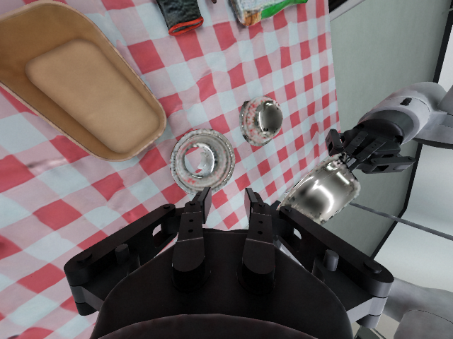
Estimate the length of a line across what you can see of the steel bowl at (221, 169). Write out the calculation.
True size ≈ 13.1 cm
Edge pixels: (169, 161), (234, 161)
Apparent size = 234 − 169 = 65 px
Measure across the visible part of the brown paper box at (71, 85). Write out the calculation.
True size ≈ 12.1 cm
Edge pixels: (44, 120), (108, 39)
Apparent size = √((108 − 44)² + (120 − 39)²) = 103 px
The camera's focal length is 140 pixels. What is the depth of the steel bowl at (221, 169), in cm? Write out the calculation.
Distance = focal length × true size ÷ apparent size = 140 × 13.1 ÷ 65 = 28.2 cm
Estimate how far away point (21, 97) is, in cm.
14.5
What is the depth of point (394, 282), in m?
0.319
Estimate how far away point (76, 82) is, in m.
0.189
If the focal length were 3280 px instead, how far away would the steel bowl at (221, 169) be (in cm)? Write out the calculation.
Distance = focal length × true size ÷ apparent size = 3280 × 13.1 ÷ 65 = 661.0 cm
